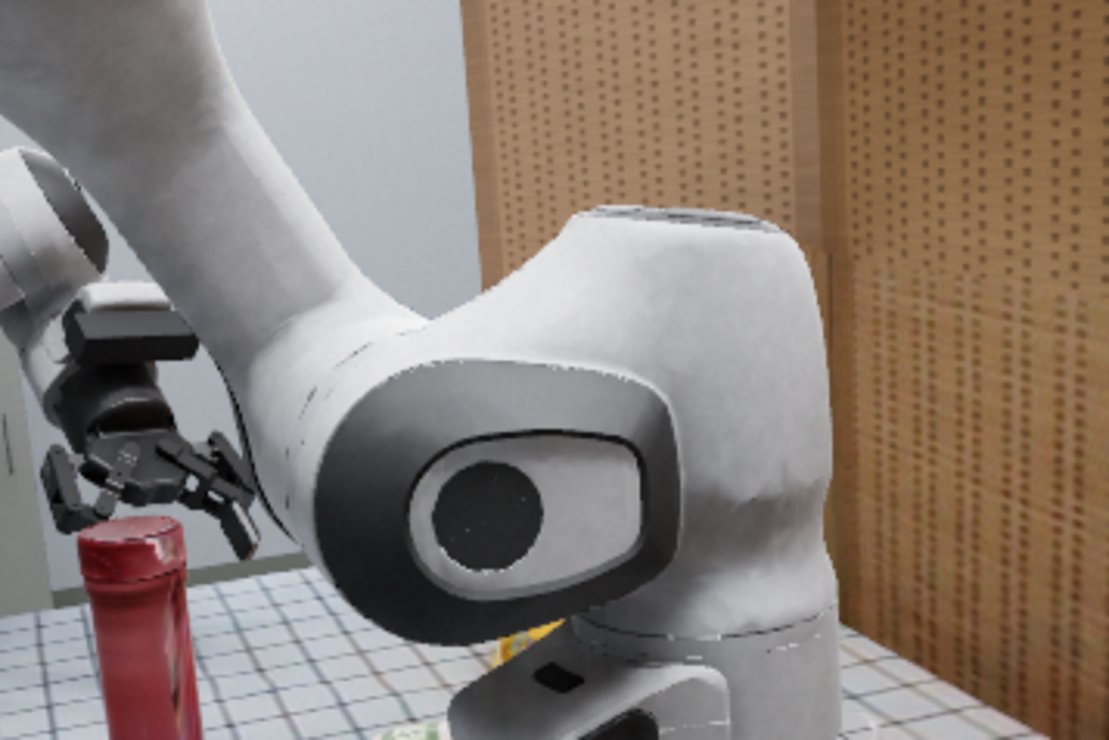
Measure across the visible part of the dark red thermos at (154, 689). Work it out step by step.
Real size ≈ 5.6 cm
Opposite edges: (103, 698), (198, 683)
Size in pixels = √((198 - 103)² + (698 - 683)²) = 96 px
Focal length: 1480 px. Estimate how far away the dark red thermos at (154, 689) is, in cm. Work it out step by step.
Distance from the camera = focal length · real size / size in pixels = 1480 · 5.6 / 96 = 86.3 cm
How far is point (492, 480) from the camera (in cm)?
42.3
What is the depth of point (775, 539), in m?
0.462
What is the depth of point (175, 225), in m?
0.510
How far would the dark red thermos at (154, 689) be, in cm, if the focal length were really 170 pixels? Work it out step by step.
Distance from the camera = focal length · real size / size in pixels = 170 · 5.6 / 96 = 9.9 cm
